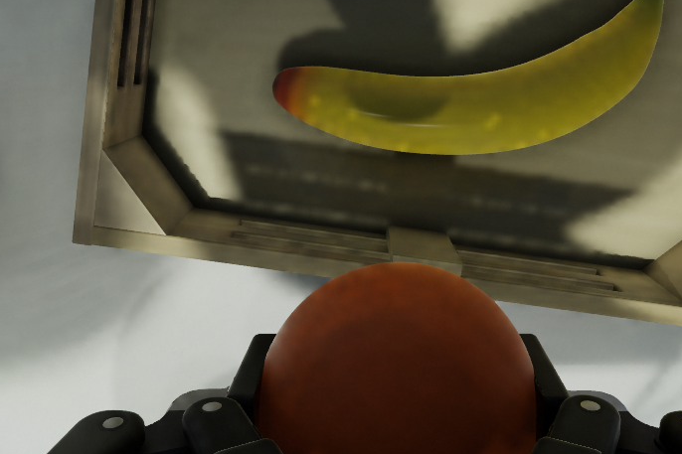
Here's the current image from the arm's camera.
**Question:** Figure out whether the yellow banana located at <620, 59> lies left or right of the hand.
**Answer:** right

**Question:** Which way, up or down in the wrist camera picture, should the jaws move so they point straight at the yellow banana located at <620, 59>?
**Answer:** up

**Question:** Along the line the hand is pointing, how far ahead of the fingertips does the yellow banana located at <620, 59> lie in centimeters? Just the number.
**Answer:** 9.6

